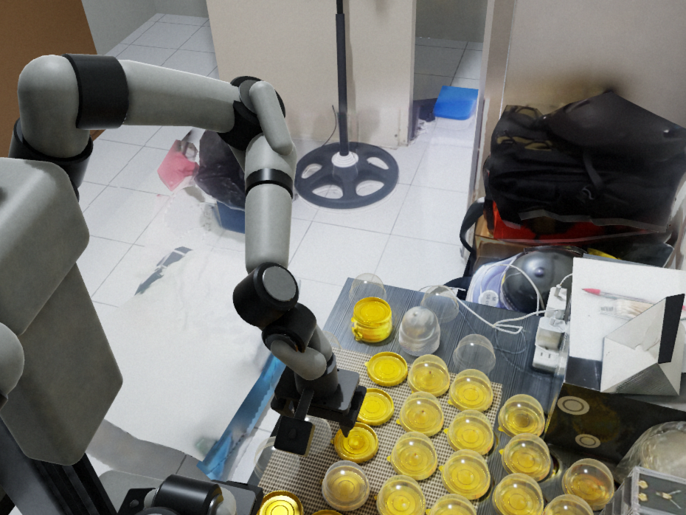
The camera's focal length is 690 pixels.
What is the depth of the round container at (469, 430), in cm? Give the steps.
Physical size ≈ 6.6 cm
Opposite edges: (448, 428), (493, 434)
Size in pixels = √((493 − 448)² + (434 − 428)²) = 45 px
Distance = focal length × physical size / size in pixels = 690 × 6.6 / 45 = 101.2 cm
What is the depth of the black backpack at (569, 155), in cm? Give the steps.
Physical size ≈ 27.1 cm
Opposite edges: (564, 105), (576, 221)
Size in pixels = √((576 − 564)² + (221 − 105)²) = 117 px
Distance = focal length × physical size / size in pixels = 690 × 27.1 / 117 = 159.8 cm
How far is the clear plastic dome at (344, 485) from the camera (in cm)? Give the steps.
Physical size ≈ 7.0 cm
Opposite edges: (333, 463), (356, 509)
Size in pixels = √((356 − 333)² + (509 − 463)²) = 51 px
Distance = focal length × physical size / size in pixels = 690 × 7.0 / 51 = 94.7 cm
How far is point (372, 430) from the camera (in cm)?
106.3
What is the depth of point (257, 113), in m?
0.919
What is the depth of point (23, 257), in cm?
74.7
